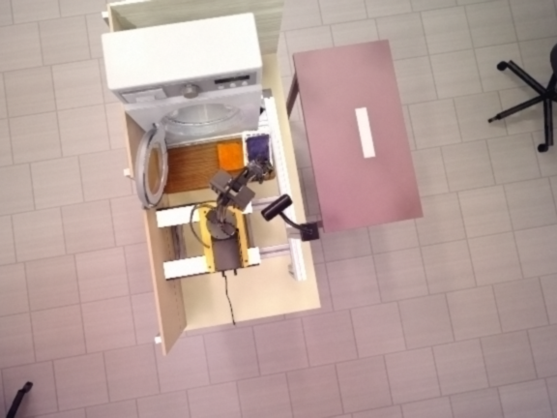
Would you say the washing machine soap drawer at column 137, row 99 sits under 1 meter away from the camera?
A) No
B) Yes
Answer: B) Yes
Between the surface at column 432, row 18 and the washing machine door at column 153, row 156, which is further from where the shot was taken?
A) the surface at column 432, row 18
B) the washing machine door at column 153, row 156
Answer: A) the surface at column 432, row 18
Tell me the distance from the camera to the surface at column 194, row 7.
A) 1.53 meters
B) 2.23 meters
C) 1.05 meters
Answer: C) 1.05 meters
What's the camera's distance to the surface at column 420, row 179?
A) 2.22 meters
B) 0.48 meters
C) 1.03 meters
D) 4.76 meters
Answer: A) 2.22 meters
